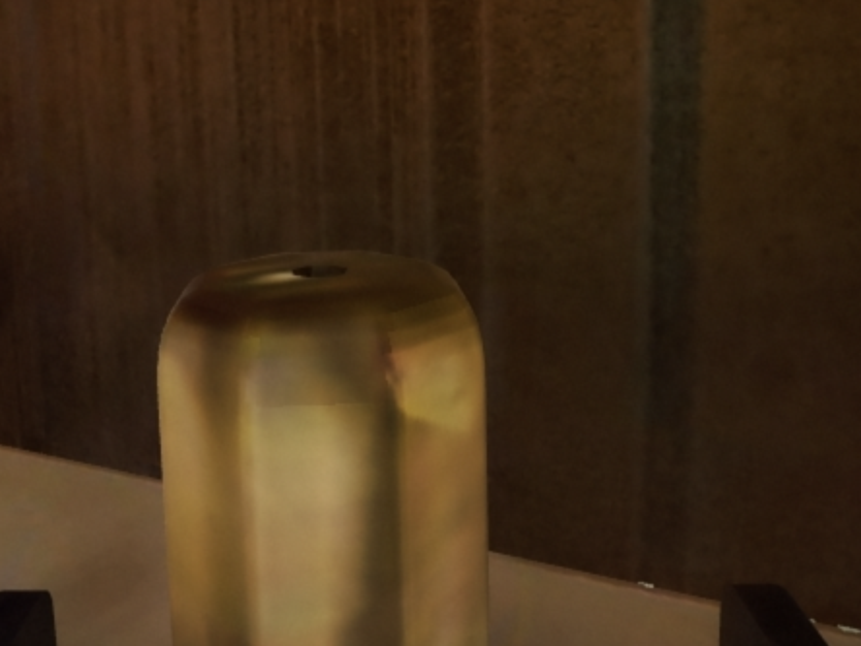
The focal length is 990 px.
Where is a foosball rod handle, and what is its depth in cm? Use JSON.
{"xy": [338, 383], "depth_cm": 9.0}
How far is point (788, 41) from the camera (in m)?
0.822
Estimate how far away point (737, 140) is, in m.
0.851
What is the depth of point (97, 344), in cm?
122.7
